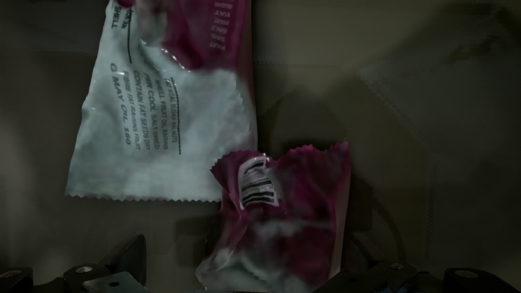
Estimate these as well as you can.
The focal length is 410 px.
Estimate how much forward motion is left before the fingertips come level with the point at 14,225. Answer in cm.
0.5 centimeters
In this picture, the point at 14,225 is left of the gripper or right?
left
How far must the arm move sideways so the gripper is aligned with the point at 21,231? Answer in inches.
left by 4.1 inches
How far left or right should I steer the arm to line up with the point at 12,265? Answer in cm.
left by 10.8 centimeters
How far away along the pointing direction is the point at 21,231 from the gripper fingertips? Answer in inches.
0.2 inches
